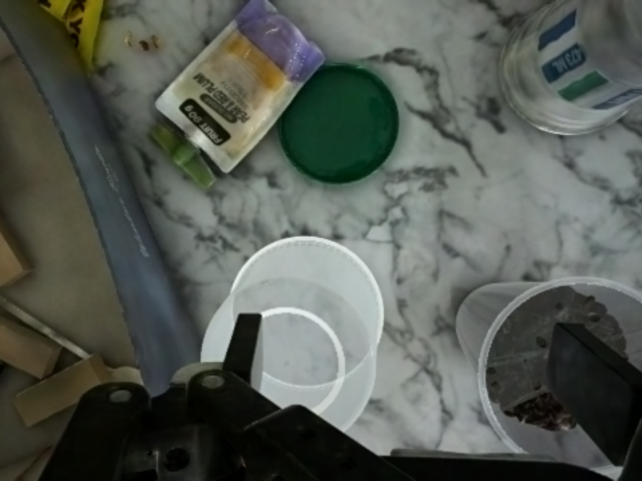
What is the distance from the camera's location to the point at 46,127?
37.8cm

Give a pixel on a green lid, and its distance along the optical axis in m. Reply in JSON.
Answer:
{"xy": [337, 119], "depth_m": 0.374}

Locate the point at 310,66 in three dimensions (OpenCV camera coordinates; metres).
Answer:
(-0.008, -0.122, 0.357)

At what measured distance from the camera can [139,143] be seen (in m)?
0.38

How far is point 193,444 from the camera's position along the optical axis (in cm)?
10.3

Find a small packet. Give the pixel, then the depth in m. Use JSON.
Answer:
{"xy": [218, 96], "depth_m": 0.358}

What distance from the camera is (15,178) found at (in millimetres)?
381

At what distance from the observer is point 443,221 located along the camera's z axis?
0.38 meters

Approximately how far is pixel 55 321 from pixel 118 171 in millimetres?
132

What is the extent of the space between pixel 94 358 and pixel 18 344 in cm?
6.2

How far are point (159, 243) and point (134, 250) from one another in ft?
0.20

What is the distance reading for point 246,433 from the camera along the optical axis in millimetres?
89

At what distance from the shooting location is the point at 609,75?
282mm

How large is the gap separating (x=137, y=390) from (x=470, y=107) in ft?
1.09

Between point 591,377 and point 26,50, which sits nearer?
point 591,377

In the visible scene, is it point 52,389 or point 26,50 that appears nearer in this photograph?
point 26,50

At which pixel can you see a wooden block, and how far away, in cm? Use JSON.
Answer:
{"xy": [31, 352], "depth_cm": 37.1}

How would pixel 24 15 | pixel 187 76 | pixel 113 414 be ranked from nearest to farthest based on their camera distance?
pixel 113 414 < pixel 24 15 < pixel 187 76

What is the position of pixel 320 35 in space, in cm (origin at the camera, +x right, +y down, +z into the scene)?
(-0.1, -15.1, 37.5)

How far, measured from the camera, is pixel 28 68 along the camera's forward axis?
0.26 m
